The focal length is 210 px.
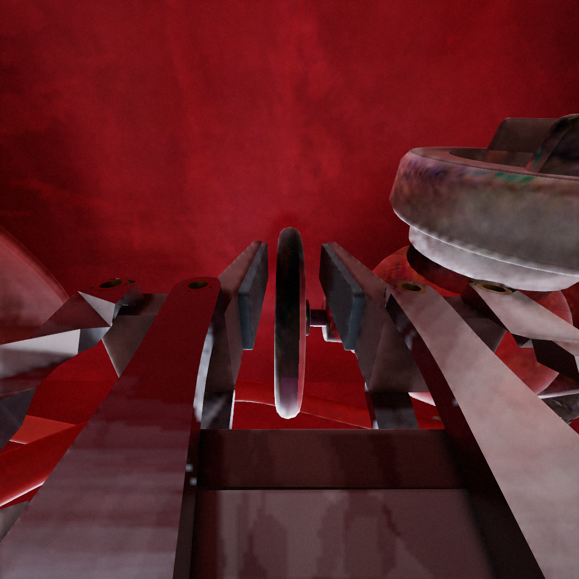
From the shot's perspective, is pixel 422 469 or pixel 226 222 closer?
pixel 422 469

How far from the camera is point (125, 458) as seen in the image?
0.016 metres

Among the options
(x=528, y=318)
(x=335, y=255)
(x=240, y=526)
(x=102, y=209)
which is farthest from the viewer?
(x=102, y=209)

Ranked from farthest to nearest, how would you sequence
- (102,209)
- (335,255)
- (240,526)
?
(102,209) > (335,255) > (240,526)

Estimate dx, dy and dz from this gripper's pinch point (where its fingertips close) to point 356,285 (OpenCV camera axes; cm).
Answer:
(1.7, 1.4, -5.1)

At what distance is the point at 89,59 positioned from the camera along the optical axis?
6.19 inches

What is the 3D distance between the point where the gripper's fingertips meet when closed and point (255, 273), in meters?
0.047

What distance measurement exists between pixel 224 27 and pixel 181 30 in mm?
30

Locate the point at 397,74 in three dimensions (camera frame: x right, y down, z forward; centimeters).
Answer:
(8.3, -16.5, 16.3)

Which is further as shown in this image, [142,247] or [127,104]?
[142,247]

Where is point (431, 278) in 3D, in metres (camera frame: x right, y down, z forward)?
(0.074, -0.006, 0.111)

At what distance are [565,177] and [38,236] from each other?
1.274 feet

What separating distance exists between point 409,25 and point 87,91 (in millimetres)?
246

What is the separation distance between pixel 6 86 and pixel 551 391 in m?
0.430

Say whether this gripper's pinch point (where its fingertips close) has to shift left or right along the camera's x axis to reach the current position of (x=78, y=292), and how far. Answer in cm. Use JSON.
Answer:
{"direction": "left", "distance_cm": 4.4}

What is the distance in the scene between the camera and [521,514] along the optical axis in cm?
1.4

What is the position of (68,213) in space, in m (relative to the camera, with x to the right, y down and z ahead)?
(-0.225, -0.077, 0.216)

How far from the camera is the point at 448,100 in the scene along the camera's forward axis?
0.563 feet

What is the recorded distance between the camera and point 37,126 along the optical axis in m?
0.178

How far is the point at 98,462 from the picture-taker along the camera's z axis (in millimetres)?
16

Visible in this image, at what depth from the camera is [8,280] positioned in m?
0.166

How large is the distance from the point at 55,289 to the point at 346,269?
0.767ft

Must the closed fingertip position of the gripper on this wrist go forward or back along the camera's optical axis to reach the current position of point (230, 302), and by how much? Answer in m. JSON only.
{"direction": "back", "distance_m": 0.064}

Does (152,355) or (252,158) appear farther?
(252,158)

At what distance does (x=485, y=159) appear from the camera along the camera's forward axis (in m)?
0.118

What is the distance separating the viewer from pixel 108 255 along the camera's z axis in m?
0.241
